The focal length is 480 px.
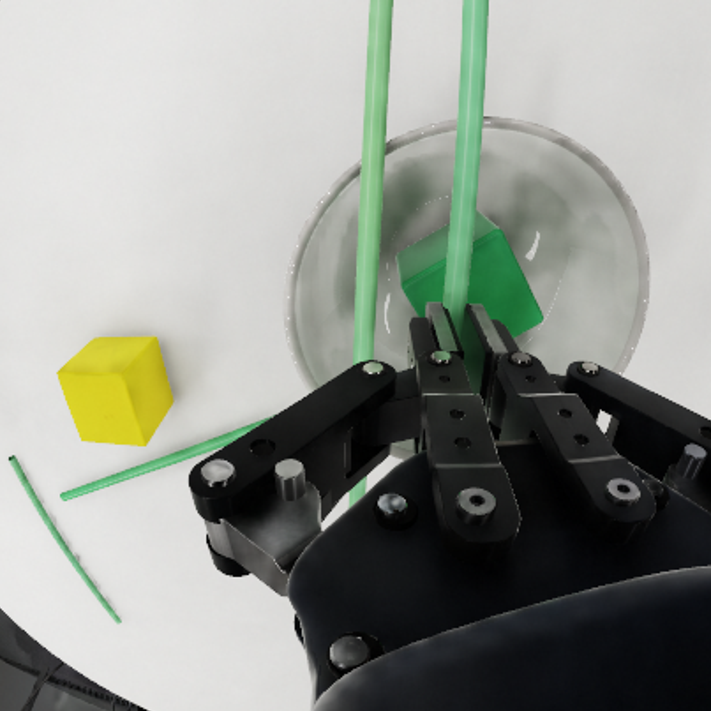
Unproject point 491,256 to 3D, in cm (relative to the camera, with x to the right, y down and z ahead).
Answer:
(5.7, -4.1, 19.0)

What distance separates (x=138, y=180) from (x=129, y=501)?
0.840 feet

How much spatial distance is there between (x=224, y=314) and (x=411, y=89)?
16.3 centimetres

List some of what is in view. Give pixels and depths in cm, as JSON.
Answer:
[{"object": "yellow block", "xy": [101, 380], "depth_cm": 23.8}, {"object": "green stick", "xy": [470, 127], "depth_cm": 12.7}]

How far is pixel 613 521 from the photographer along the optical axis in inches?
2.61

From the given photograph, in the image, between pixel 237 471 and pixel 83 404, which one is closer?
pixel 237 471

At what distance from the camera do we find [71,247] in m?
0.255

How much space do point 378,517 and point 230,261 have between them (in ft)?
0.686

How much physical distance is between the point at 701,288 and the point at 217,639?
21.95 inches

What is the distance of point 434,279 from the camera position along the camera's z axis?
0.643ft

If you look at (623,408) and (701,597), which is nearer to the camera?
(701,597)

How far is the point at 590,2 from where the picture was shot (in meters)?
0.181

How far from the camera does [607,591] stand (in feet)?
0.126

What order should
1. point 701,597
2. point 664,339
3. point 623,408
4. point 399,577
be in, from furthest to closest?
point 664,339 > point 623,408 > point 399,577 > point 701,597

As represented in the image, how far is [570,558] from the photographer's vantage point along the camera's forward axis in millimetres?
69

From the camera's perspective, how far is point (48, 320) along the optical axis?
279 mm

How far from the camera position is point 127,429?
0.830 feet

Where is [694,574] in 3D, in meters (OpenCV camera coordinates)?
(0.034, 0.024, 0.037)
